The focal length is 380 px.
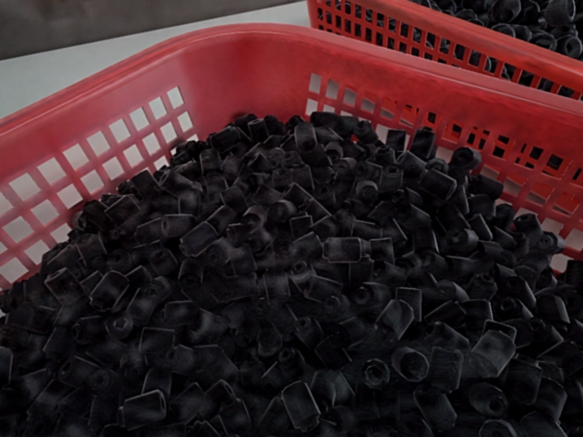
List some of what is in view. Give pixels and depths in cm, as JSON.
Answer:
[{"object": "black cylinder", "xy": [295, 398], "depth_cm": 11.6}, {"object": "red basket", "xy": [450, 29], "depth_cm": 21.1}]

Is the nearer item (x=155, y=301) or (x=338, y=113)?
(x=155, y=301)

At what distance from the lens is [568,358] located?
0.383 ft

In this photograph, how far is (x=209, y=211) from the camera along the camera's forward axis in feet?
0.509

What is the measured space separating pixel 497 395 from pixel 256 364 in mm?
77

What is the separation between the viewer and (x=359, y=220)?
0.154m

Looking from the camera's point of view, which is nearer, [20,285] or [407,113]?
[20,285]

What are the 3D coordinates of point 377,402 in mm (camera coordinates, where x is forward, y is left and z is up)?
(123, -28, -59)

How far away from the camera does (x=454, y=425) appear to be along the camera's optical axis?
0.377 feet

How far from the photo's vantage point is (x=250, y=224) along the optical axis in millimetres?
147

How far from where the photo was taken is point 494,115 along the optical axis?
5.96 inches

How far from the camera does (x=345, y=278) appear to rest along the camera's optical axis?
0.456 feet

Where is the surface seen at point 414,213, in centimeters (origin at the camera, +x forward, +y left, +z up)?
(14.3, -4.6, 0.2)

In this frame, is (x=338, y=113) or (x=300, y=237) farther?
(x=338, y=113)

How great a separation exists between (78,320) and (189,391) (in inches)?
1.81

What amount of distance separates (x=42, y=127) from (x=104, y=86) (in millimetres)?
29

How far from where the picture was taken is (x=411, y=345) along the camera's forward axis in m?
0.124

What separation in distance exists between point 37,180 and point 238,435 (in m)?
0.119
